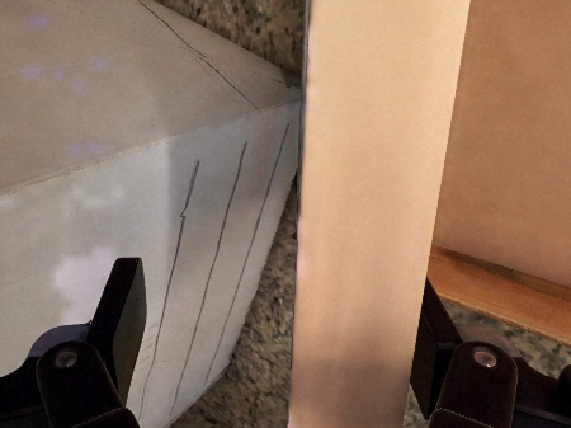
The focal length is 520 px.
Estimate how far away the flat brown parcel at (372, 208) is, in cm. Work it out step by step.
Real span ~ 2.5 cm
Endpoints: (298, 198), (435, 217)
Span in the image = sqrt((435 - 298)**2 + (217 - 198)**2) = 138 px
Depth = focal length * real span / span in the image = 520 * 2.5 / 138 = 9.4 cm
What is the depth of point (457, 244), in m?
0.314
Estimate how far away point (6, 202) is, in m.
0.183
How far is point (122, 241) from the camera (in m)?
0.250
